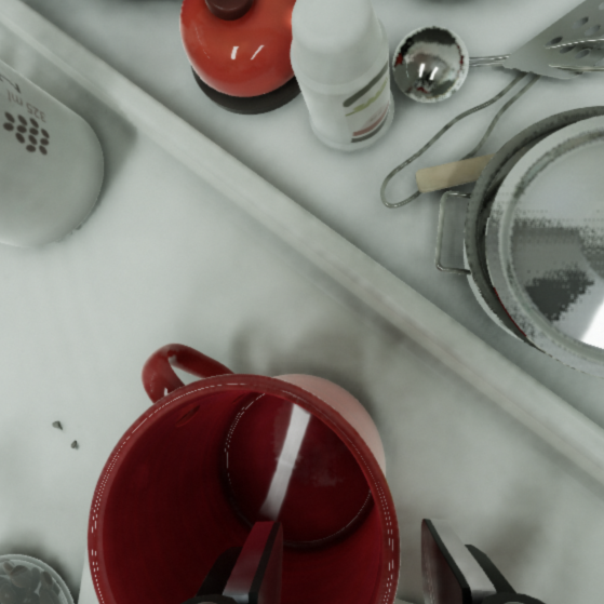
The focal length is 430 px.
From the lens, the red dome near (238, 52) is about 19.5 centimeters away.
Looking through the camera, the point at (558, 5) is about 19.7 centimeters away.
Ranking the point at (295, 576) and the white bottle near (323, 35) by depth, the farther comes out as the point at (295, 576).
Seen from the camera, the point at (448, 233) lies at a depth of 20.0 centimeters.
